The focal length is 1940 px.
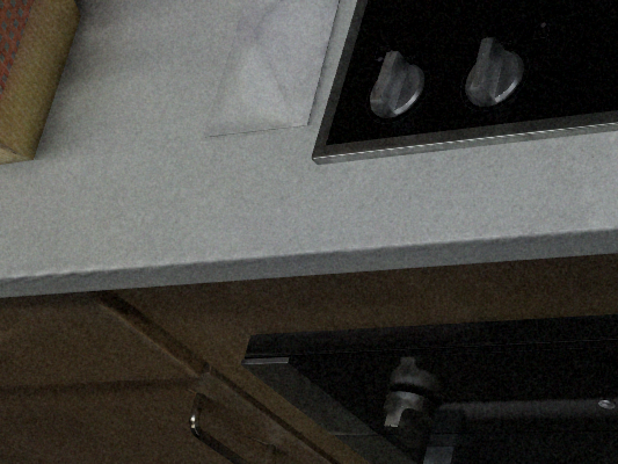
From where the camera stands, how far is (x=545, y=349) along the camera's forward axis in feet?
4.206

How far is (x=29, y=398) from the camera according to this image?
170.5cm

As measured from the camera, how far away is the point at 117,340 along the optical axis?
59.23 inches

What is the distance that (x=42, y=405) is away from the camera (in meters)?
1.713

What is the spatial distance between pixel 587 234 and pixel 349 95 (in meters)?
0.232

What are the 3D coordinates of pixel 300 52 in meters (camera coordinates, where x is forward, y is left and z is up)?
(1.351, 0.006, 0.125)

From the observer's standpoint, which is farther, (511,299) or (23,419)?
(23,419)

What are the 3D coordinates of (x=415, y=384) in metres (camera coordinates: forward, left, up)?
(1.390, -0.076, -0.109)

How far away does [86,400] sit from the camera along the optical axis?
5.486ft

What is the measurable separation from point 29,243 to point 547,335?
39.6 cm

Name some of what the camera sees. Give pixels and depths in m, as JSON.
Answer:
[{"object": "stove knob", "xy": [492, 59], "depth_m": 1.215}, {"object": "white paper", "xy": [268, 69], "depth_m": 1.370}, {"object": "oven knob", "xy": [409, 430], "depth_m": 1.399}]

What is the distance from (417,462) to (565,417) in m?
0.192

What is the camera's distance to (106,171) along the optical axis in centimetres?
142.2

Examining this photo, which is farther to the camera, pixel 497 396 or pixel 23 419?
pixel 23 419

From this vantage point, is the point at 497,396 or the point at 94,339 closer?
the point at 497,396

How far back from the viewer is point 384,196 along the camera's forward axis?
1241 mm

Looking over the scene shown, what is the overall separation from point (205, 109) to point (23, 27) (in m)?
0.174

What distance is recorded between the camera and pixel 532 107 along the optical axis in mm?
1196
